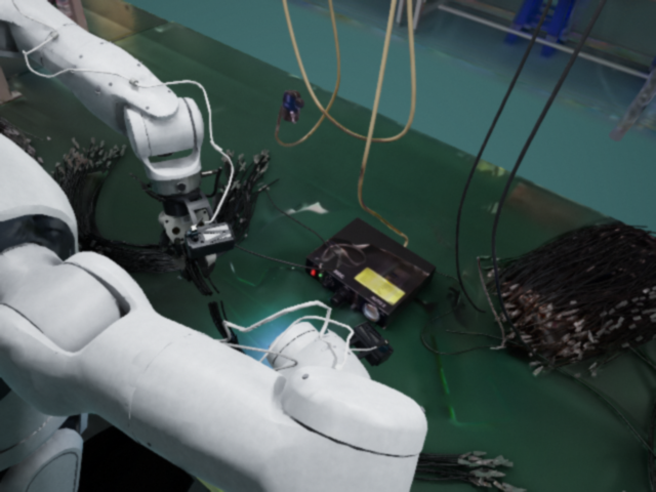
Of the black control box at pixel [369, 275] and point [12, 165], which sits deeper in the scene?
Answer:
The black control box at pixel [369, 275]
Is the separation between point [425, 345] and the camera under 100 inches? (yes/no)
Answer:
Yes
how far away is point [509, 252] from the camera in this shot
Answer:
52 inches
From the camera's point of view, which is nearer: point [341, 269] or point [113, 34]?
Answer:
Point [341, 269]
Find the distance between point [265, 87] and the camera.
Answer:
71 inches
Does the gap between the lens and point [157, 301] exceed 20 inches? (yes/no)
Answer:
Yes
